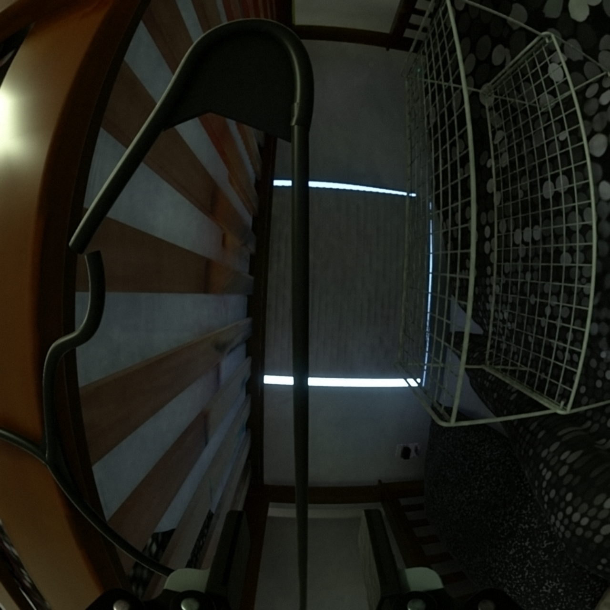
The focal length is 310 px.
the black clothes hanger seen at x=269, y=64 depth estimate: 79 mm
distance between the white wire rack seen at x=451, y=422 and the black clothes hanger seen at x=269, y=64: 351 mm
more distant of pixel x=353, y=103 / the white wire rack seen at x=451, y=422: pixel x=353, y=103
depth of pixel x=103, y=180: 222 mm
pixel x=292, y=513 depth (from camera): 1177 mm
